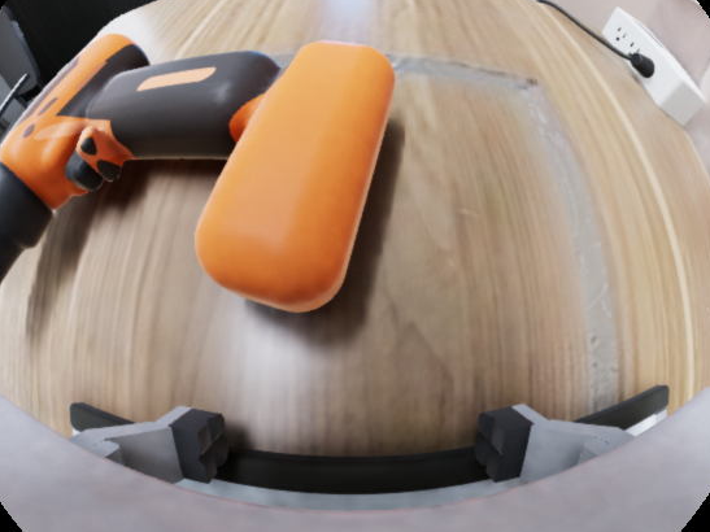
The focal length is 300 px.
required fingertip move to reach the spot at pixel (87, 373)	5 inches to the left, then 0 inches up, then 0 inches forward.
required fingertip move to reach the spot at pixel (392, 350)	1 inch to the right, then 1 inch up, then 1 inch forward.
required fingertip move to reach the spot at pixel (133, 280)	4 inches to the left, then 2 inches up, then 1 inch forward.
